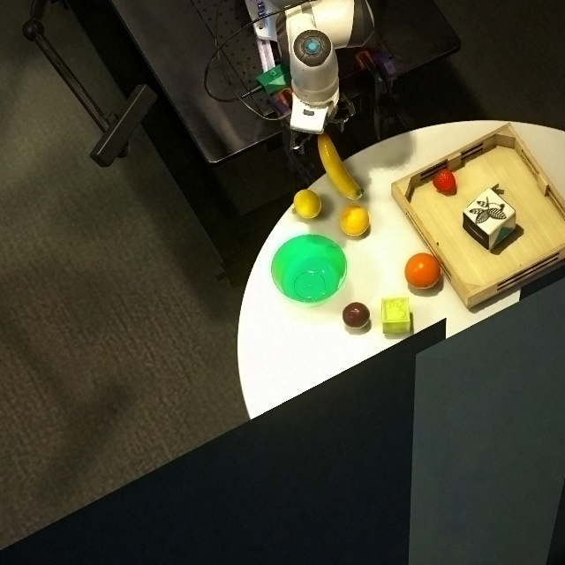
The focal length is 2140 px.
In the actual world, the yellow-green toy block at (396, 312) is how far from the yellow toy banana at (342, 178), in feet? Just the number.
=> 1.1
Find the depth of the yellow orange toy fruit at (356, 226). In feet, please. Just the number.
=> 14.1
How far back from the lens is the toy lemon at (309, 198), in feet? Just the number.
=> 14.2
Compute the depth of the yellow-green toy block at (396, 312) in camera coordinates. In feet, please. Just the number.
=> 13.8
